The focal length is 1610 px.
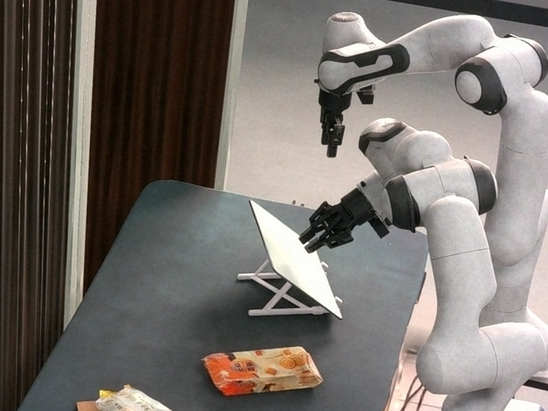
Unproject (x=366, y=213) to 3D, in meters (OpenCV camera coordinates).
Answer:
(0.202, 0.017, 3.527)

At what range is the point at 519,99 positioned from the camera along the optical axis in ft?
10.570

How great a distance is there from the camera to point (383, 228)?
3561 millimetres

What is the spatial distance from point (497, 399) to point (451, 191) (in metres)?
0.396

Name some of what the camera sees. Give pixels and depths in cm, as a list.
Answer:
- white folding stand (251, 275): 372.1 cm
- white board (299, 268): 360.4 cm

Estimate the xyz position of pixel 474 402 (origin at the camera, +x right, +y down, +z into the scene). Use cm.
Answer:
(37.2, 36.6, 299.8)

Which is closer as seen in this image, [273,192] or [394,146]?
[394,146]

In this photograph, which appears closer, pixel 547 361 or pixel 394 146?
pixel 394 146

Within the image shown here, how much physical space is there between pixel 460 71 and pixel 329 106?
0.509 metres

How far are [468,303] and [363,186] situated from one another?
66.1 centimetres

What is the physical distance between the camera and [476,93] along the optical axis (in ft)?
10.498

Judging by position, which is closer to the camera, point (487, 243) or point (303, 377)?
point (487, 243)

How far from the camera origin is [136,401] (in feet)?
10.665

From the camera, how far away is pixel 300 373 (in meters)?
3.382

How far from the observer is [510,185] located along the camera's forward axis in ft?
10.767

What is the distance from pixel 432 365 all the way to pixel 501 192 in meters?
0.543

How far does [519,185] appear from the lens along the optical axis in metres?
3.274

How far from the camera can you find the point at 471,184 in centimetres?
303.3
